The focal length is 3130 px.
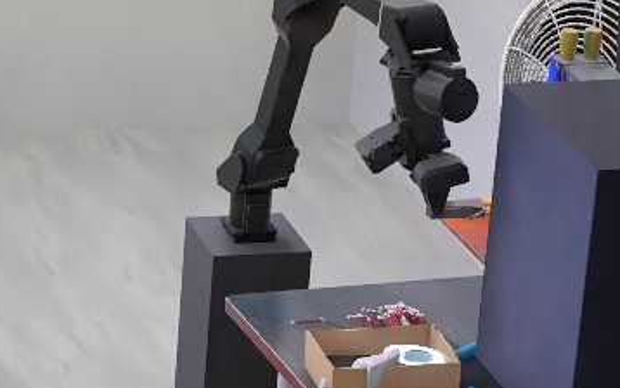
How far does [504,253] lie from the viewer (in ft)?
12.64

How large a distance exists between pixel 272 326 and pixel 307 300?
10.3cm

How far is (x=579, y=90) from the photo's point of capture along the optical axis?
382.8 cm

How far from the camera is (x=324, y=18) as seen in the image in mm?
4090

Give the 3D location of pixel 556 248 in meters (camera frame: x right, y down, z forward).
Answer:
(0.291, 0.064, 3.698)

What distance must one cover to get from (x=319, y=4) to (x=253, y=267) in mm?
399

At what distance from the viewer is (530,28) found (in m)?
4.76

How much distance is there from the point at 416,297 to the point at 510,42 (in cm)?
77.9

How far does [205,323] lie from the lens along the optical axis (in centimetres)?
427.8

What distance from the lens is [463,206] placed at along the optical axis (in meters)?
3.98

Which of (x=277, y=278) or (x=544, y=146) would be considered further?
(x=277, y=278)

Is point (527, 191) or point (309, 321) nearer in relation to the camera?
point (527, 191)

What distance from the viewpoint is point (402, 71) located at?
3883mm

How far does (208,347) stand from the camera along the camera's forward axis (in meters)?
4.28

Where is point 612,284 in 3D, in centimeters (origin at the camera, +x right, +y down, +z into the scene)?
(35.1, 10.6, 363.9)

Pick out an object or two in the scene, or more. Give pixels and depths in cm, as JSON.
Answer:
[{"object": "small cardboard box", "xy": [433, 373], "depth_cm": 381.0}, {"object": "translucent plastic bag", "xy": [380, 361], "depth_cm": 378.4}]

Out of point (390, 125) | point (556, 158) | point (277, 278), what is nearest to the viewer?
point (556, 158)

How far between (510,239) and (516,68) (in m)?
0.99
